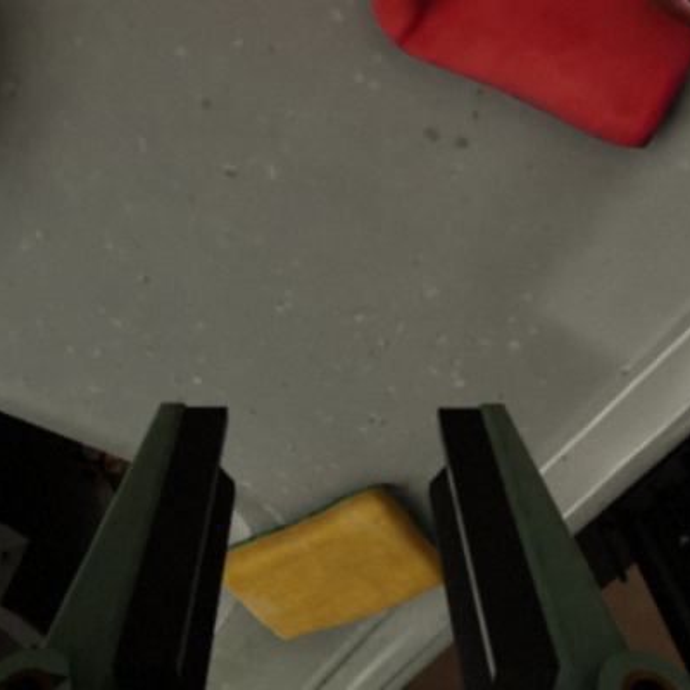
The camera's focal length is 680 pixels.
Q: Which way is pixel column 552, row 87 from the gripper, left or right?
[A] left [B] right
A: [B] right
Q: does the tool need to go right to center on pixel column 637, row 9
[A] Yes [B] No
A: [A] Yes
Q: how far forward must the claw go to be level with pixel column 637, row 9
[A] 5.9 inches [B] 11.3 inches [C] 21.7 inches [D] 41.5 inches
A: [A] 5.9 inches
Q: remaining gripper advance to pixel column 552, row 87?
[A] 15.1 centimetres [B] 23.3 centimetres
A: [A] 15.1 centimetres
